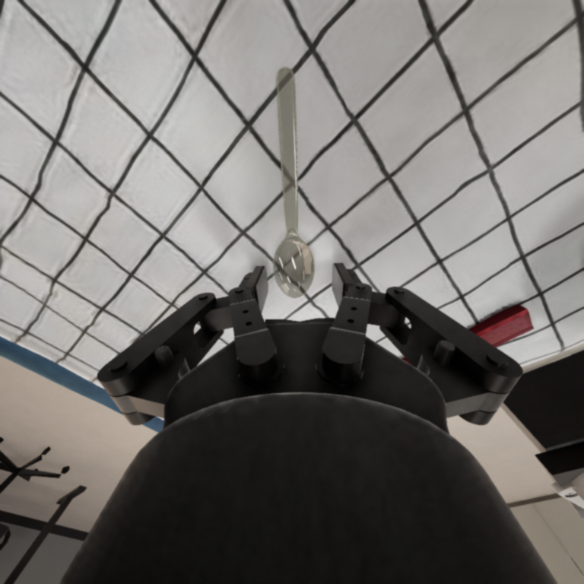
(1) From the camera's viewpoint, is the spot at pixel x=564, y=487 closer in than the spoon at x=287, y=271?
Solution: No
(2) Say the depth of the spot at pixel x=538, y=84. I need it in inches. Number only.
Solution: 4.2
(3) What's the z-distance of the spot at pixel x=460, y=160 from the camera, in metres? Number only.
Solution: 0.127
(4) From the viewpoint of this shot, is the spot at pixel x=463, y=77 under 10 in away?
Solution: Yes
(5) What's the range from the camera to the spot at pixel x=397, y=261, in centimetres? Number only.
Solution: 15.8
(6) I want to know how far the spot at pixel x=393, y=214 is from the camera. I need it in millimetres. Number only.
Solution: 141
